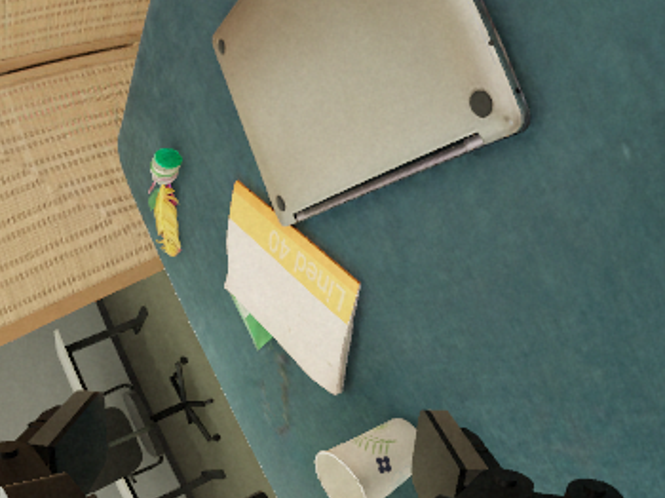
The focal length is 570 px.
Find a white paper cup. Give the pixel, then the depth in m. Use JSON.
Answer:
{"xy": [371, 457], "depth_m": 0.456}

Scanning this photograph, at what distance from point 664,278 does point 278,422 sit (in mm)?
591

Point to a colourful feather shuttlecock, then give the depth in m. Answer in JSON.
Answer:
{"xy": [160, 166], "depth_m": 0.718}

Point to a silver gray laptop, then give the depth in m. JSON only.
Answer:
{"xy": [318, 29], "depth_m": 0.405}

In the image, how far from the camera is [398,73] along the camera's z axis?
0.358 m

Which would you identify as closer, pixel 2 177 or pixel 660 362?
pixel 660 362

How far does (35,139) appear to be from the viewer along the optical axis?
99.0cm

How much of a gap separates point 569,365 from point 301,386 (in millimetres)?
383

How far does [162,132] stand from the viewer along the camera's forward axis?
75.4cm

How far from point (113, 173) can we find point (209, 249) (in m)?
0.462

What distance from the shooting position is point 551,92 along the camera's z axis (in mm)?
291

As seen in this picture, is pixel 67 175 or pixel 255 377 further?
pixel 67 175

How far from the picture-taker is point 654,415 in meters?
0.290

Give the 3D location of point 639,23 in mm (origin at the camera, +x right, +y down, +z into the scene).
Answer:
(150, -111, 236)

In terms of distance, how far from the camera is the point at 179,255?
2.817 ft

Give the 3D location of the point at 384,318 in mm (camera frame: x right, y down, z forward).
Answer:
(45, 59, 482)

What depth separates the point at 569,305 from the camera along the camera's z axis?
324mm

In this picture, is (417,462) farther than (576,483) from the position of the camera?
Yes

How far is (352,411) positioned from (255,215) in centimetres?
23.0

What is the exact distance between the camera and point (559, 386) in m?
0.347
